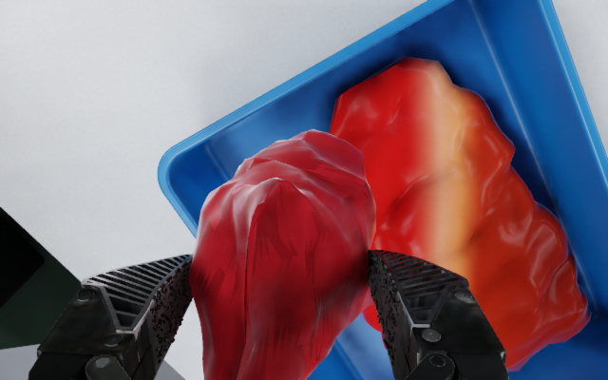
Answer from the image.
From the viewpoint of this photo, the red bag located at column 255, row 284 is 15.1 cm away.
Behind the spot at column 485, row 364, at a greater camera distance, sits the spot at column 211, row 309, by 4.2 cm.
Measured from the camera, the spot at column 539, row 355 is 37.8 cm away.
How much farther the spot at column 28, row 297 is than the spot at column 385, row 11 from the camera: 61.1 cm.
The spot at column 217, row 184 lies at roughly 32.3 cm from the camera.
The spot at column 467, row 273 has a depth from the camera of 30.5 cm.
The distance of the red bag located at column 255, row 284 from the spot at column 28, row 297 is about 92.5 cm.
